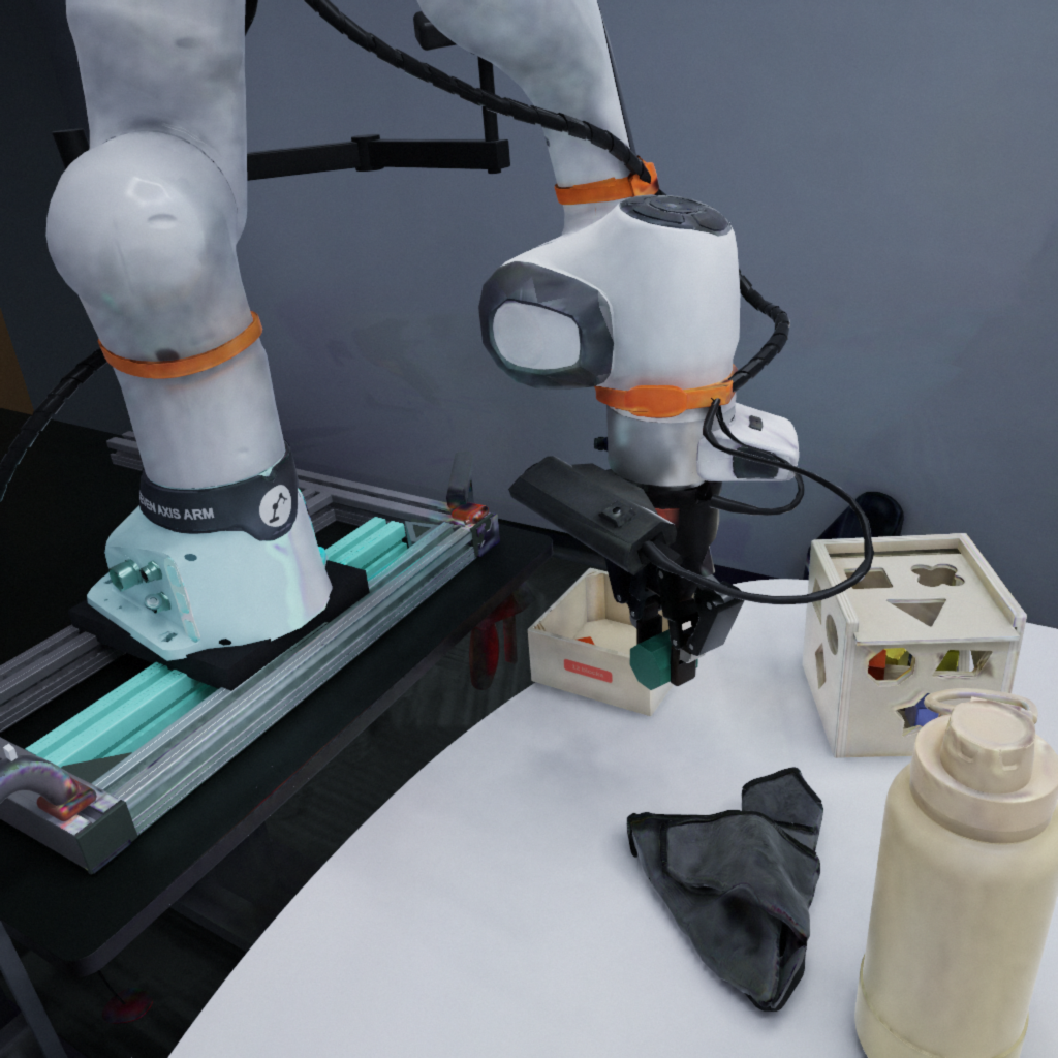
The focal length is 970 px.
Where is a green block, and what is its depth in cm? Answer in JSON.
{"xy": [656, 651], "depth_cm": 74.7}
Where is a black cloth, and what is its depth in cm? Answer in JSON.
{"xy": [730, 912], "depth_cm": 65.3}
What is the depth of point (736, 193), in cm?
201.6
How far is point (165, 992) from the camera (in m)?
1.556
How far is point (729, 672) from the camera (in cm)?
95.9
